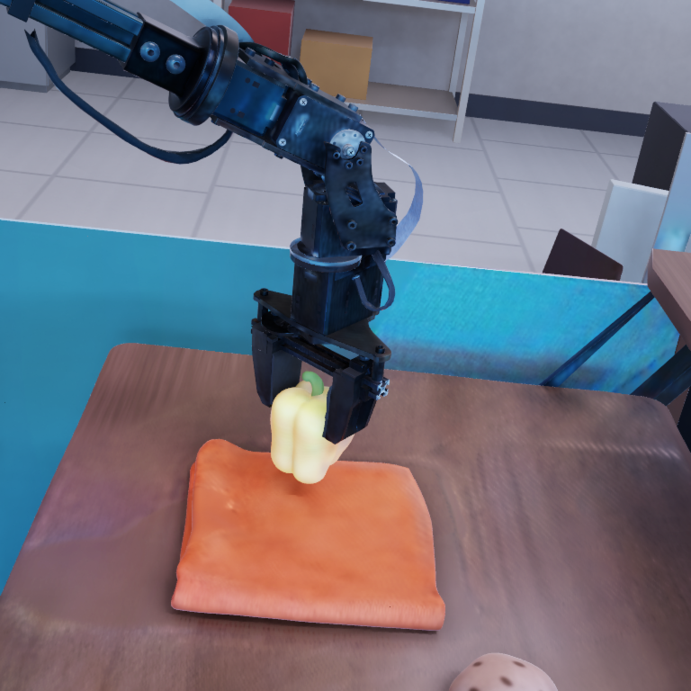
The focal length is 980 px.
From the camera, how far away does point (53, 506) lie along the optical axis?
0.597 metres

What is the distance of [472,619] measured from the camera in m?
0.553

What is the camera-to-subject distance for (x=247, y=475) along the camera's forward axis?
625mm

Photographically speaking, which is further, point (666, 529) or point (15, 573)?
point (666, 529)

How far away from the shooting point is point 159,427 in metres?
0.684

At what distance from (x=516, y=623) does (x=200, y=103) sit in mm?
331

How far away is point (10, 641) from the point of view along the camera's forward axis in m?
0.500

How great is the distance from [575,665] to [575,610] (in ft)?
0.144

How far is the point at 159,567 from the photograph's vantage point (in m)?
0.561

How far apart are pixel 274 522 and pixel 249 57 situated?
10.65 inches

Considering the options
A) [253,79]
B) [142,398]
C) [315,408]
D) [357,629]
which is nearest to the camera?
[253,79]

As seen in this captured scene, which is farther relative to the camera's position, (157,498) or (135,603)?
(157,498)

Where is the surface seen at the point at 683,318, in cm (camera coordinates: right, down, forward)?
(22.2, -1.8, 64.6)

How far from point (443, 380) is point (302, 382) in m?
0.215

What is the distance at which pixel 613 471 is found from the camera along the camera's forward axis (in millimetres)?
702

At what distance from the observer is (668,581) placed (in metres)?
0.601

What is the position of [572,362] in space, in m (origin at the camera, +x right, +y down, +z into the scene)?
(0.184, 0.013, 0.793)

